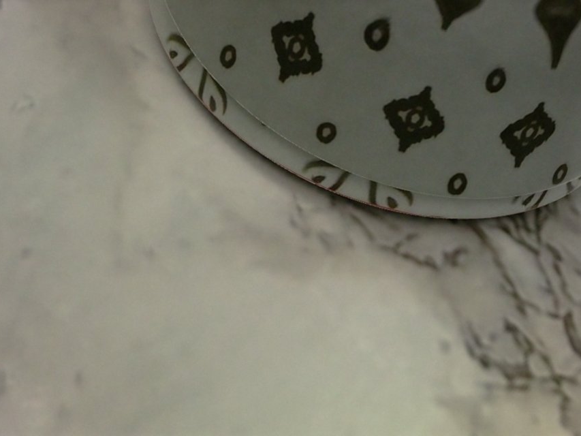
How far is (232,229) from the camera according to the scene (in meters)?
0.16

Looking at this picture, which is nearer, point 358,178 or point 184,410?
point 184,410

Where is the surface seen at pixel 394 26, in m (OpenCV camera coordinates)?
(0.017, -0.032, 0.138)

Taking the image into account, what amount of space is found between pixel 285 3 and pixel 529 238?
7.1cm

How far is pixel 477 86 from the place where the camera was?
142 millimetres

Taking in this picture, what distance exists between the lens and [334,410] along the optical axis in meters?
0.14

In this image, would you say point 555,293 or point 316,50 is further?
point 555,293

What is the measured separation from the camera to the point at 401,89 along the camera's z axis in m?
0.14

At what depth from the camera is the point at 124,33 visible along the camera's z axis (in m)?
0.18

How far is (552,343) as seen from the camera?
6.26 inches

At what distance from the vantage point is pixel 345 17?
140 mm

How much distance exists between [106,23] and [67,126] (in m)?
0.03

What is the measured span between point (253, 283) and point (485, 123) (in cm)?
5.1

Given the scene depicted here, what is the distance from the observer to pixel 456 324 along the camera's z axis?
0.16 metres

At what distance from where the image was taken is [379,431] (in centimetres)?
14.2

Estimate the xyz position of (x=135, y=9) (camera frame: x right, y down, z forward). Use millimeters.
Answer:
(-34, -46, 184)

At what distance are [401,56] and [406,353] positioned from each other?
0.174ft

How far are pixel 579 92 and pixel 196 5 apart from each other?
0.241ft

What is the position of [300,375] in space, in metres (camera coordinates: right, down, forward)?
(0.002, 0.027, 0.144)

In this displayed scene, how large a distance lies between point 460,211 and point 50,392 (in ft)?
0.28

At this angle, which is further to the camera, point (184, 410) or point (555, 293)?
point (555, 293)
